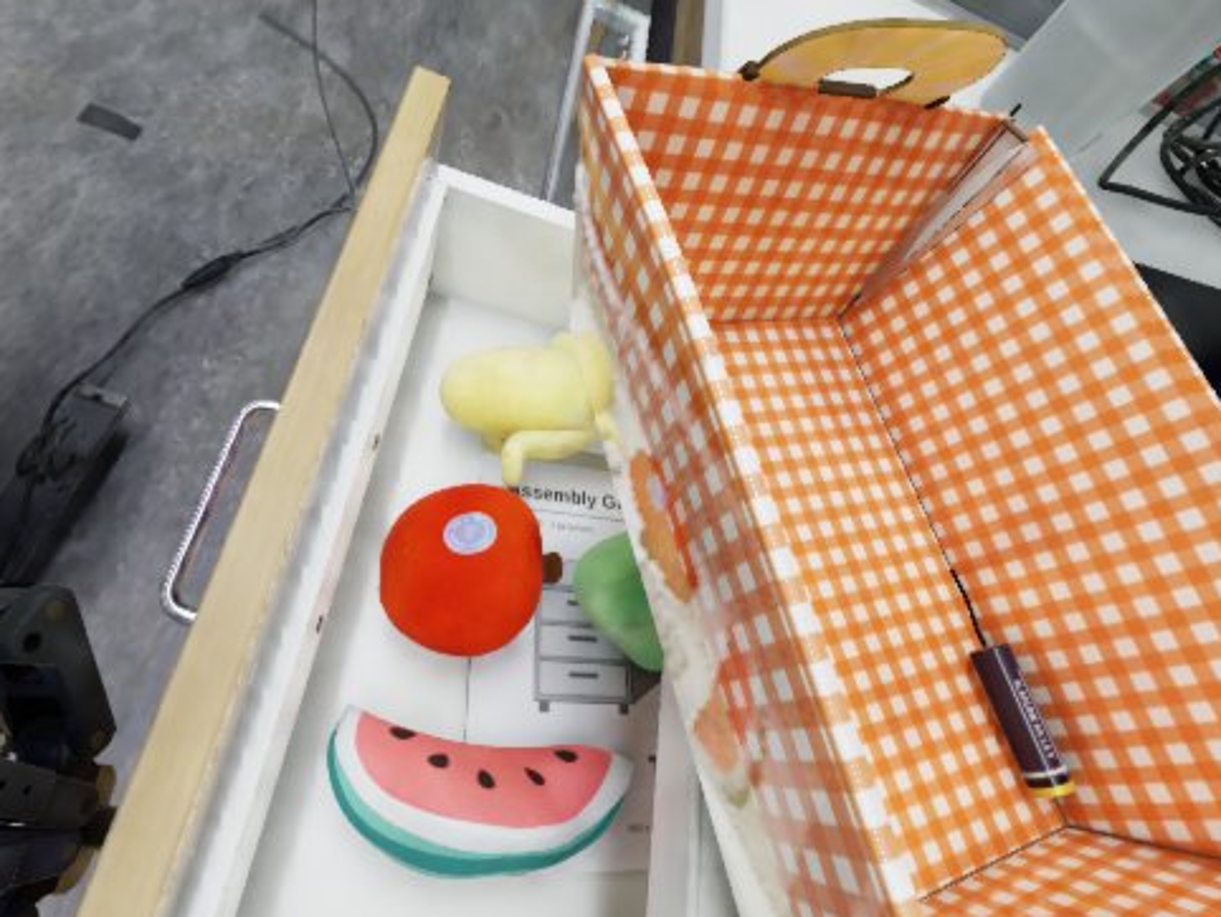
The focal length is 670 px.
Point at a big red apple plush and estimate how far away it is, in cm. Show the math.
Position in the image: (482, 538)
Endpoints: (401, 633), (529, 505)
Apparent size = √((529 − 401)² + (633 − 505)²) = 181 px
True size ≈ 8.2 cm
Depth = focal length × true size ÷ apparent size = 670 × 8.2 ÷ 181 = 30.4 cm
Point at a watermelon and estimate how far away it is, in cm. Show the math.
Position in the image: (454, 806)
Endpoints: (329, 780), (608, 828)
Apparent size = √((608 − 329)² + (828 − 780)²) = 283 px
True size ≈ 12.1 cm
Depth = focal length × true size ÷ apparent size = 670 × 12.1 ÷ 283 = 28.6 cm
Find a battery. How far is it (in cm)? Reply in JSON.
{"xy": [996, 685], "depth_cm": 23.8}
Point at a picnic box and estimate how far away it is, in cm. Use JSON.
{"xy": [882, 335], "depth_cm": 29.0}
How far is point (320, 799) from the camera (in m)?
0.303
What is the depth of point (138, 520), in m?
0.974
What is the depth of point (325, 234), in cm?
128.8
